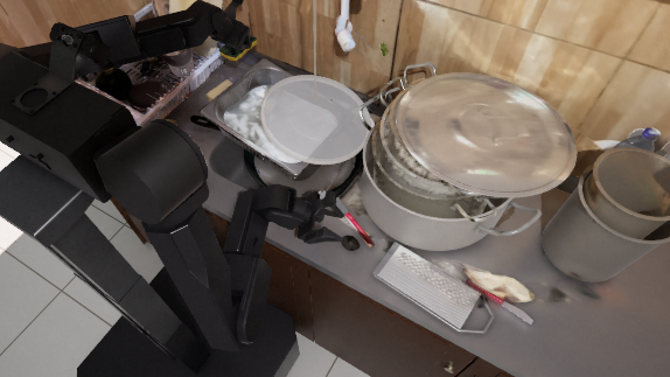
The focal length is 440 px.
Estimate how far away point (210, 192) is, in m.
1.20
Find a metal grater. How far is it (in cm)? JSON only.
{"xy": [421, 274], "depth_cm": 103.9}
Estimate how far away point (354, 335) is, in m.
1.40
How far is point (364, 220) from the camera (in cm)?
113.6
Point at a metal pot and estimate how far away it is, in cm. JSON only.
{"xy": [585, 258], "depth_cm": 94.6}
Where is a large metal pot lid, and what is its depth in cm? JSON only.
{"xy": [537, 148], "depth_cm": 91.5}
